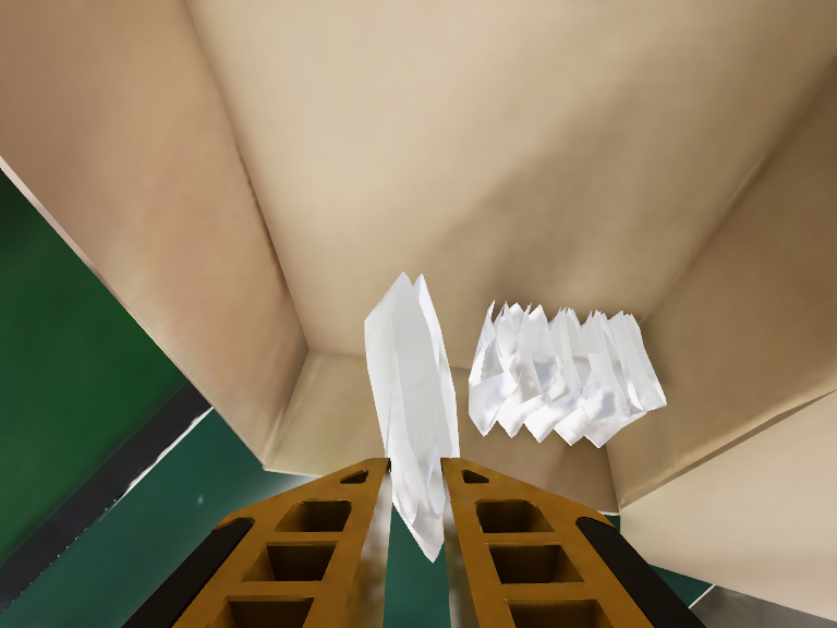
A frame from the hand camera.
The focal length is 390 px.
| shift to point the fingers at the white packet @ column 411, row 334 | 0.001 m to the left, 0.022 m up. |
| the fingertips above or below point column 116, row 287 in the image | Below. |
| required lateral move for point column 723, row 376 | Right. |
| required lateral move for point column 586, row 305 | Right. |
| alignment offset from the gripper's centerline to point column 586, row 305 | 0.117 m to the right, 0.028 m down. |
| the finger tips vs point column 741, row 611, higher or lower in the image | Higher. |
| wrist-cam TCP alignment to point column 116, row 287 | 0.108 m to the left, 0.026 m up. |
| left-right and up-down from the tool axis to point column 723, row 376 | 0.148 m to the right, 0.029 m down. |
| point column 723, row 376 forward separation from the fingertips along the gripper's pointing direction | 0.087 m. |
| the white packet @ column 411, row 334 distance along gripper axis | 0.032 m. |
